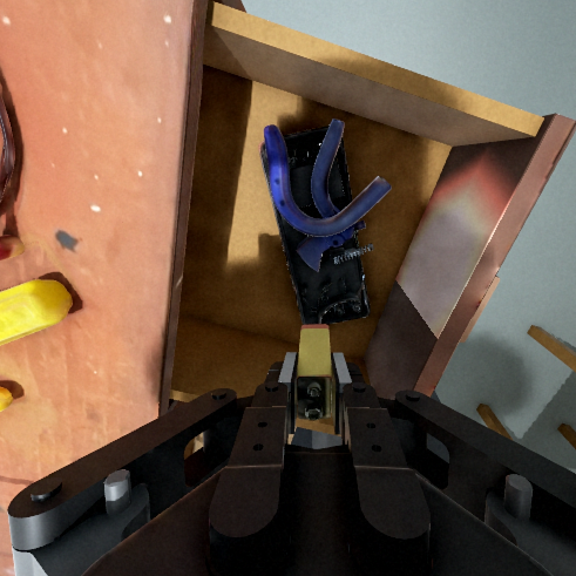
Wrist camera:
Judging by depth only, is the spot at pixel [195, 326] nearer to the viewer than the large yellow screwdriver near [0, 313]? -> no
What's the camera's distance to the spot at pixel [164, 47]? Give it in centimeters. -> 13.6 centimeters
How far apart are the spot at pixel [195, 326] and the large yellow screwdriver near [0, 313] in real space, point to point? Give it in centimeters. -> 17.7 centimeters
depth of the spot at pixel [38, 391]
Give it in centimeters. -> 23.0 centimeters
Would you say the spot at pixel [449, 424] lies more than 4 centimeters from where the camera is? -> yes
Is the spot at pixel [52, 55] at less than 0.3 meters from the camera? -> yes
